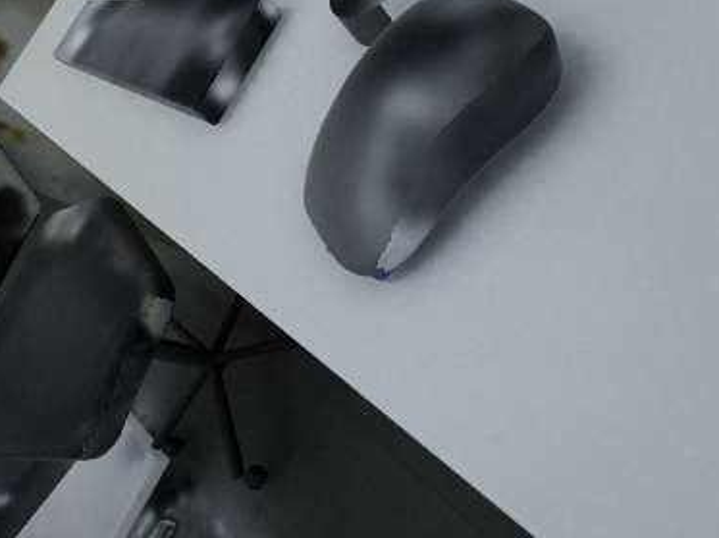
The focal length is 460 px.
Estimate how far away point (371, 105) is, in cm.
14.2
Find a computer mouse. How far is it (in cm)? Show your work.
Position in the image: (372, 170)
Edge pixels: (316, 229), (524, 5)
Size in the image = sqrt((524 - 316)^2 + (229 - 5)^2) = 306 px
Real size ≈ 9.9 cm
Depth = focal length * real size / size in the image = 460 * 9.9 / 306 = 14.9 cm
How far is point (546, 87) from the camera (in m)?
0.14
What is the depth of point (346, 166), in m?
0.15
